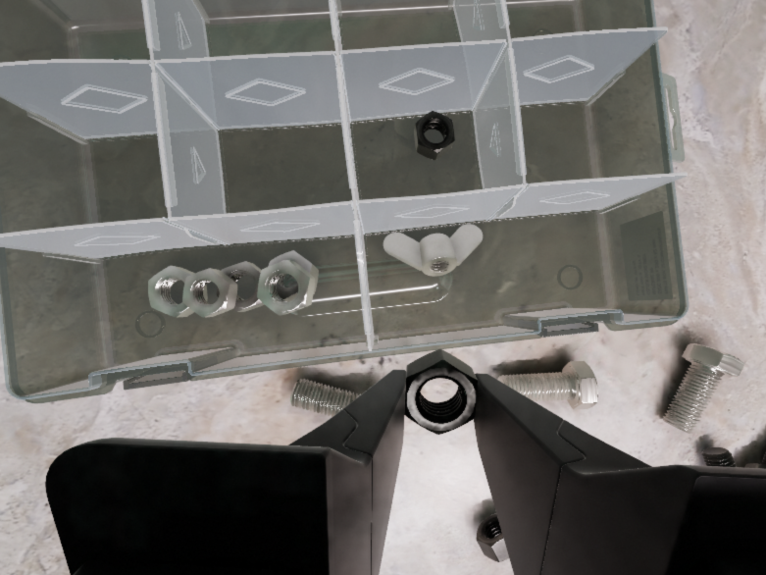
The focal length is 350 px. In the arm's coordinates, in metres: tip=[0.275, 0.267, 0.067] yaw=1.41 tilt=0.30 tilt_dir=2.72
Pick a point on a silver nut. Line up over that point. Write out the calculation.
Silver nut: at (160, 302)
Where the gripper would land: (408, 350)
Offset right in the image: about -0.130 m
Offset up in the image: about 0.022 m
Image right, in the arm's axes = (cos(yaw), sin(yaw)) = (cos(1.41), sin(1.41)) = (0.160, 0.987)
Image up, in the arm's axes = (-sin(yaw), cos(yaw)) = (-0.987, 0.160)
Move = offset right * image right + offset up * image up = -0.130 * (0.160, 0.987) + 0.022 * (-0.987, 0.160) = (-0.043, -0.125) m
Target = tip + move = (0.275, 0.267) + (-0.043, -0.125) = (0.232, 0.142) m
Distance to move = sqrt((-0.043)^2 + (-0.125)^2) = 0.132 m
Already lined up (within 0.02 m)? 0.132 >= 0.02, so no
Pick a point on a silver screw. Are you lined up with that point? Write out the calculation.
Silver screw: at (708, 363)
Where the gripper would land: (408, 350)
Offset right in the image: about 0.164 m
Offset up in the image: about 0.000 m
Image right, in the arm's axes = (cos(yaw), sin(yaw)) = (cos(1.41), sin(1.41)) = (0.160, 0.987)
Image up, in the arm's axes = (-sin(yaw), cos(yaw)) = (-0.987, 0.160)
Move = offset right * image right + offset up * image up = 0.164 * (0.160, 0.987) + 0.000 * (-0.987, 0.160) = (0.026, 0.162) m
Target = tip + move = (0.275, 0.267) + (0.026, 0.162) = (0.301, 0.429) m
Distance to move = sqrt(0.026^2 + 0.162^2) = 0.164 m
Lined up (within 0.02 m)? 0.164 >= 0.02, so no
